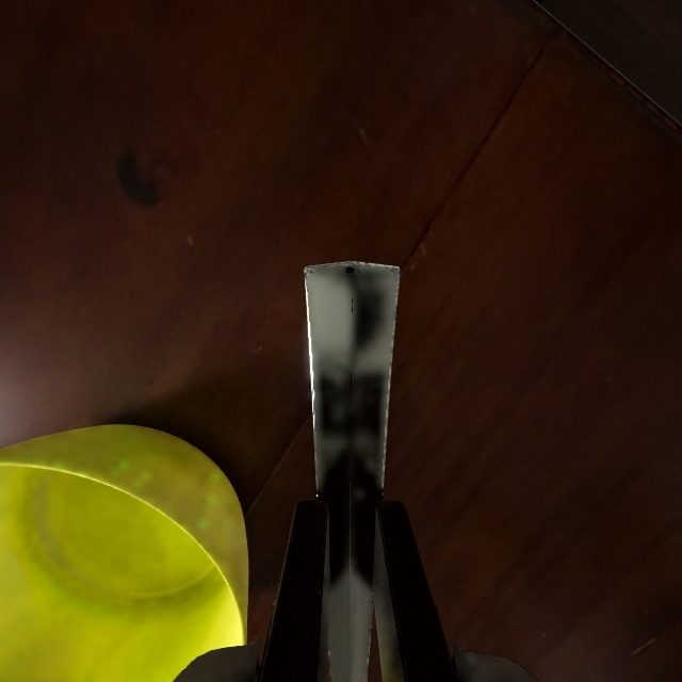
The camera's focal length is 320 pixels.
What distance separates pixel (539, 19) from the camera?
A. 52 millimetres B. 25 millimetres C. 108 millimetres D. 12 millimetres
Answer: C
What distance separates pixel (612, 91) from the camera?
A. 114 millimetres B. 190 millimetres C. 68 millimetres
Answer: A
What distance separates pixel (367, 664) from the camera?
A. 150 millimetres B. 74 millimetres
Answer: B
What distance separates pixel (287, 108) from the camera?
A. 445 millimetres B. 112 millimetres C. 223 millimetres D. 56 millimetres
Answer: B
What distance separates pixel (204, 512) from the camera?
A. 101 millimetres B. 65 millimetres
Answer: A
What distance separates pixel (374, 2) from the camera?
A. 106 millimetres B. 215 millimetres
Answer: A
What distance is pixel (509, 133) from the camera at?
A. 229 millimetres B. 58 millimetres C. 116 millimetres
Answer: C
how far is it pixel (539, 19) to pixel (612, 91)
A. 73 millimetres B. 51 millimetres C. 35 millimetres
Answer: C
